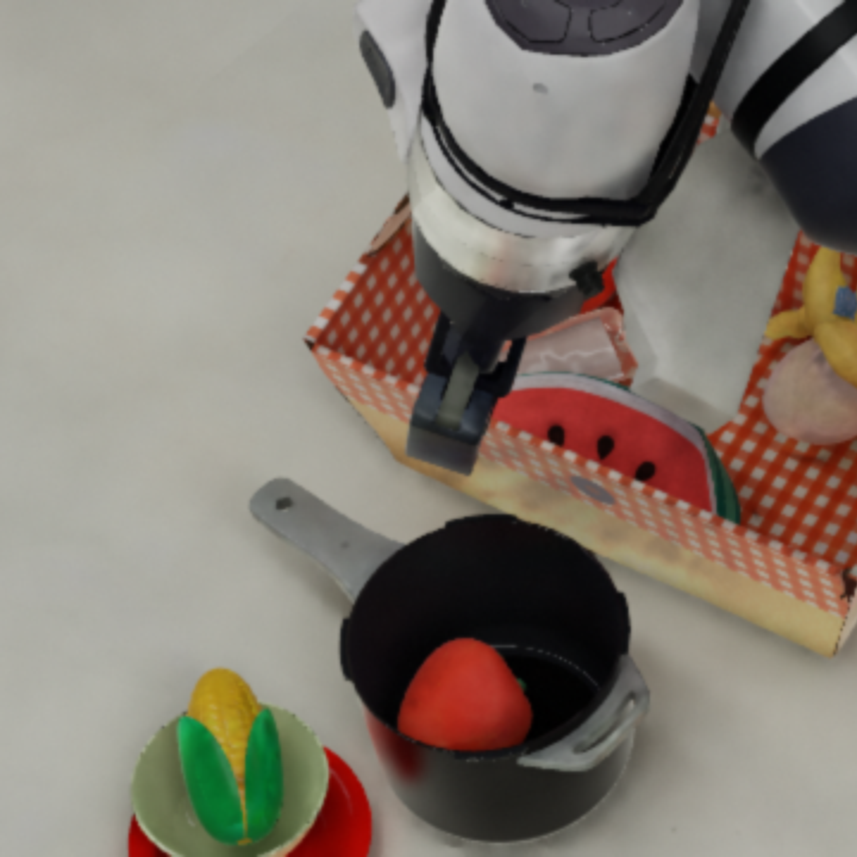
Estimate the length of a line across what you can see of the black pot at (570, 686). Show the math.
Real span ≈ 11.3 cm
Opposite edges: (353, 687), (599, 562)
Span in the image = √((599 - 353)² + (687 - 562)²) = 276 px
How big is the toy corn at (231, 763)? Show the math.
Real span ≈ 7.5 cm
Opposite edges: (219, 666), (241, 844)
Span in the image = √((241 - 219)² + (844 - 666)²) = 179 px
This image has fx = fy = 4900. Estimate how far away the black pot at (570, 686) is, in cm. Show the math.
Depth = focal length × real span / span in the image = 4900 × 11.3 / 276 = 200.6 cm
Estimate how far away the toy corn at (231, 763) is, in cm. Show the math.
Depth = focal length × real span / span in the image = 4900 × 7.5 / 179 = 205.3 cm
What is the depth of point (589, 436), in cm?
205.8
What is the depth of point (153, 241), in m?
2.198
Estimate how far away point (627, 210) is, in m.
1.726
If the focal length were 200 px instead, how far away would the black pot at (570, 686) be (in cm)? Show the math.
Depth = focal length × real span / span in the image = 200 × 11.3 / 276 = 8.2 cm
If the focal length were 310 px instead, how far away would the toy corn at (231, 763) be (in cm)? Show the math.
Depth = focal length × real span / span in the image = 310 × 7.5 / 179 = 13.0 cm
